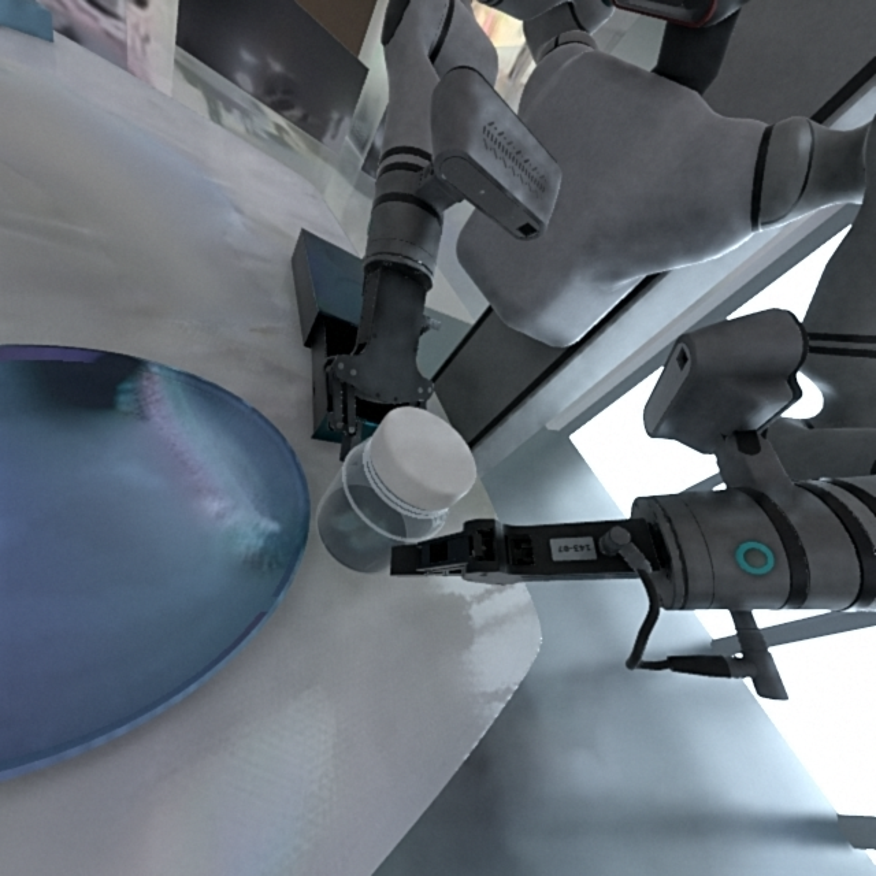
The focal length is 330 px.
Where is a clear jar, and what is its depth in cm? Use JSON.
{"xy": [345, 515], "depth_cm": 20.2}
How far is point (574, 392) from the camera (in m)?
0.648
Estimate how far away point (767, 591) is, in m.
0.137
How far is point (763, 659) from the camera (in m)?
0.139
